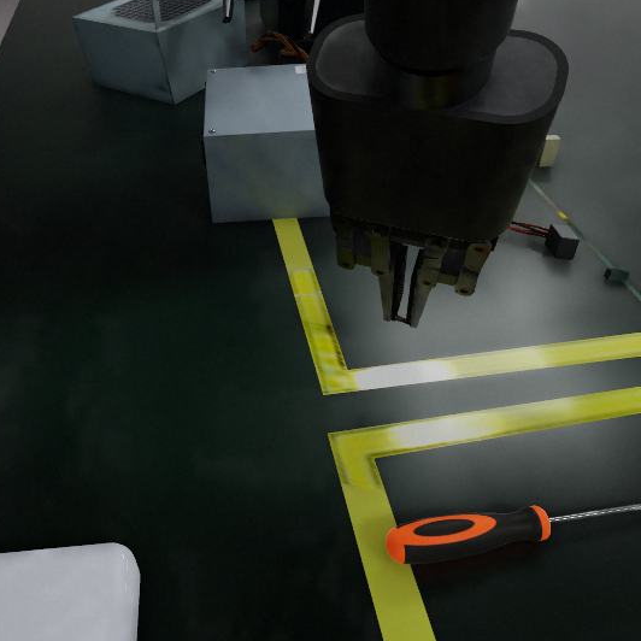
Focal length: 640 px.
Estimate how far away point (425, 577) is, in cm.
33.6
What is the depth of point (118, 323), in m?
0.50
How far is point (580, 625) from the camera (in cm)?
31.5
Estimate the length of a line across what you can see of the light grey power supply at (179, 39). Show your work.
True span: about 21.5 cm
Endpoints: (89, 71), (244, 17)
Span in the image = sqrt((244 - 89)^2 + (71 - 17)^2) = 164 px
